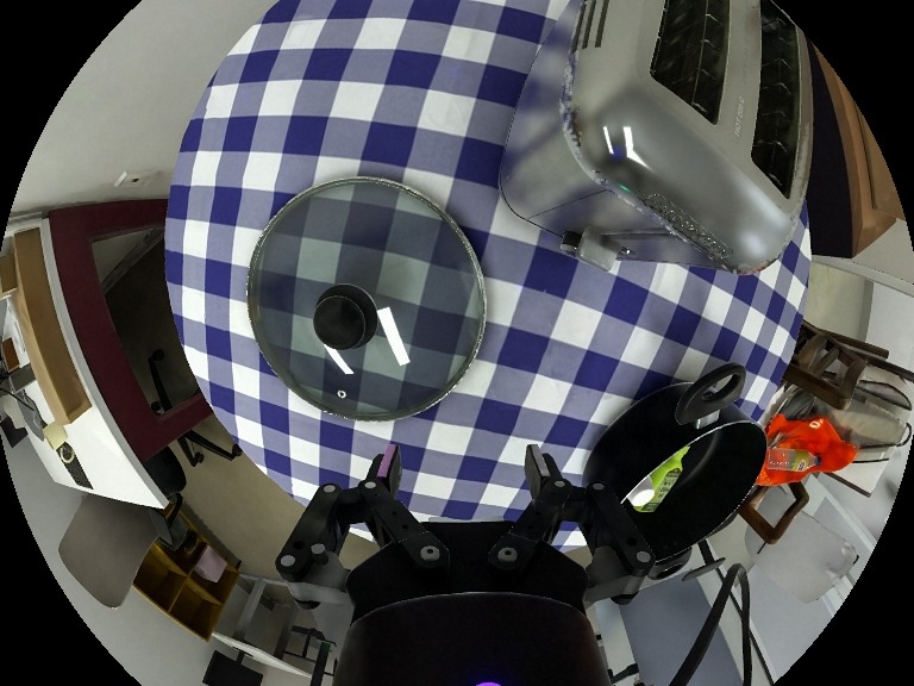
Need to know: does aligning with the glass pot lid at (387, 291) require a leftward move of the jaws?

yes

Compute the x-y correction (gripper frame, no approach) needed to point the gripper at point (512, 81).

46 mm right, 291 mm up

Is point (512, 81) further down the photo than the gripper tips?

no

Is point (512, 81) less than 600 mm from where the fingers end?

yes

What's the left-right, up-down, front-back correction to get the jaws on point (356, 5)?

105 mm left, 400 mm up, 69 mm forward

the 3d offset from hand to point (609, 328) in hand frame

152 mm right, 59 mm up, 125 mm forward

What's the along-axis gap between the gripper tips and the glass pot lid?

90 mm

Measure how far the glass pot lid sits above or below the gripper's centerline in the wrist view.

94 mm up

